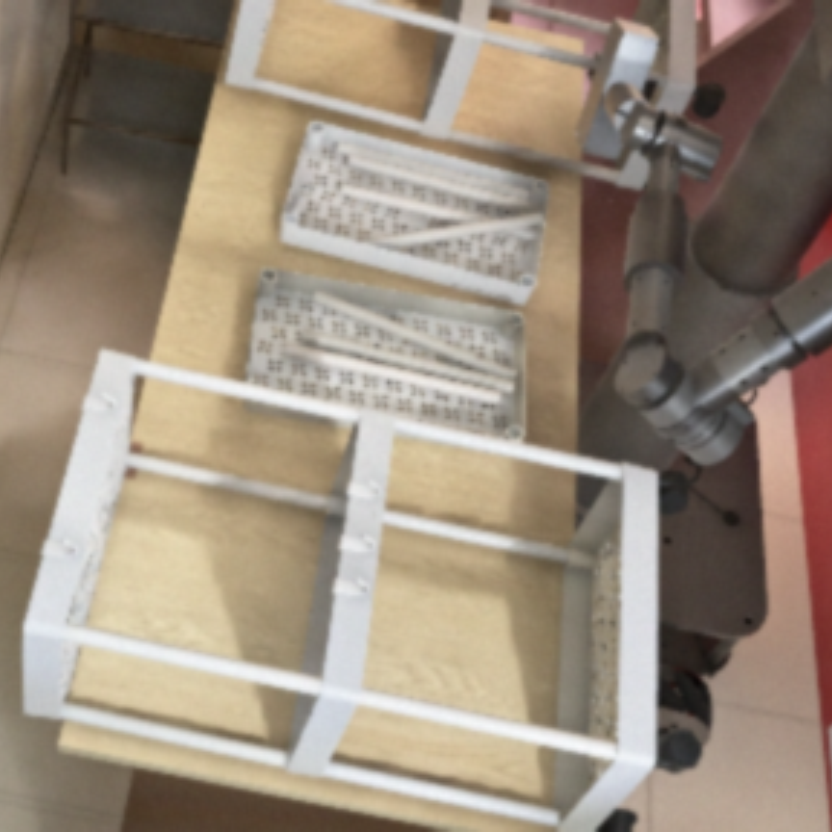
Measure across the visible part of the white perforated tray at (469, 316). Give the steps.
Physical size: about 33.6 cm
Edges: (251, 329), (525, 377)
Apparent size = sqrt((525 - 251)^2 + (377 - 329)^2) = 278 px
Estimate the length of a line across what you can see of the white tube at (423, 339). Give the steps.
Physical size: about 26.1 cm
Edges: (315, 296), (514, 376)
Apparent size = sqrt((514 - 315)^2 + (376 - 296)^2) = 214 px
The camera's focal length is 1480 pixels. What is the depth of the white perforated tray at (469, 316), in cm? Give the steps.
Distance from the camera = focal length * physical size / apparent size = 1480 * 33.6 / 278 = 178.9 cm
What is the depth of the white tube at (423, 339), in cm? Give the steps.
Distance from the camera = focal length * physical size / apparent size = 1480 * 26.1 / 214 = 180.5 cm
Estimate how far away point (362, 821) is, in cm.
156.2
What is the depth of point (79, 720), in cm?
146.8
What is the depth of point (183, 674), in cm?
152.5
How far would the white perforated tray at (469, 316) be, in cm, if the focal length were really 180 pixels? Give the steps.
Distance from the camera = focal length * physical size / apparent size = 180 * 33.6 / 278 = 21.8 cm
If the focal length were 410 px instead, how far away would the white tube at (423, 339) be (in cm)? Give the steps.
Distance from the camera = focal length * physical size / apparent size = 410 * 26.1 / 214 = 50.0 cm
